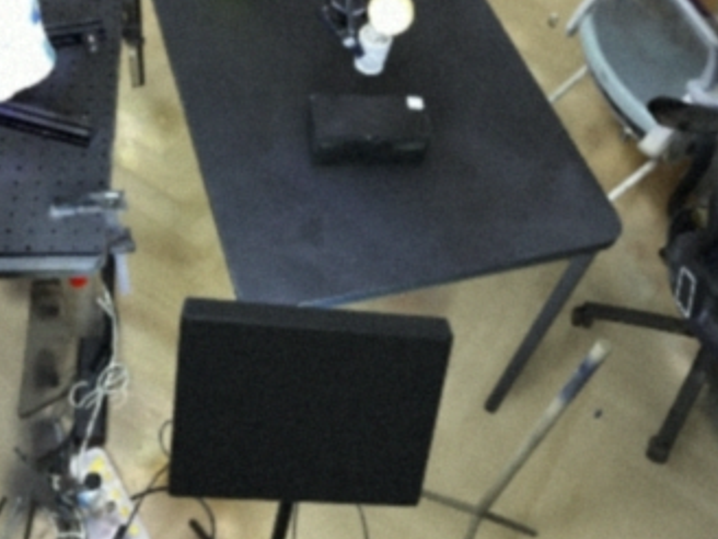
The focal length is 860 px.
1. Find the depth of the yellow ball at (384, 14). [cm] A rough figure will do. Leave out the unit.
132
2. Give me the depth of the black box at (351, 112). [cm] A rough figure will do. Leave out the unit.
144
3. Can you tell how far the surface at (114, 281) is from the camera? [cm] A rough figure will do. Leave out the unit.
213
